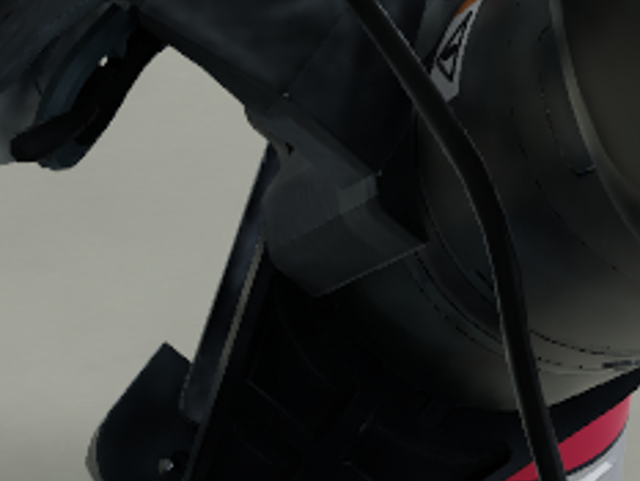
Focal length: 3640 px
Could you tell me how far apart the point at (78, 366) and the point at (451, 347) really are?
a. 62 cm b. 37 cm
b
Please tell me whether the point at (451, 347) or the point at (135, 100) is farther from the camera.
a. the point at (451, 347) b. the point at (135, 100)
b
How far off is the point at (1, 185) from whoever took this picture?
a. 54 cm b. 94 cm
b
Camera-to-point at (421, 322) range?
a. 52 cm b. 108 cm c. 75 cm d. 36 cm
a
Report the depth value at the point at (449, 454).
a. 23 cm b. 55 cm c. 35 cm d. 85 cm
b
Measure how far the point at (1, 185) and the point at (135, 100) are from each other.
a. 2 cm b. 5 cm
b
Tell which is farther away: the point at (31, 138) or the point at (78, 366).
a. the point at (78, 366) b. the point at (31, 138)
a
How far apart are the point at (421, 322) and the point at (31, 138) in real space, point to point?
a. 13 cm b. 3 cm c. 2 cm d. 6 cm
d
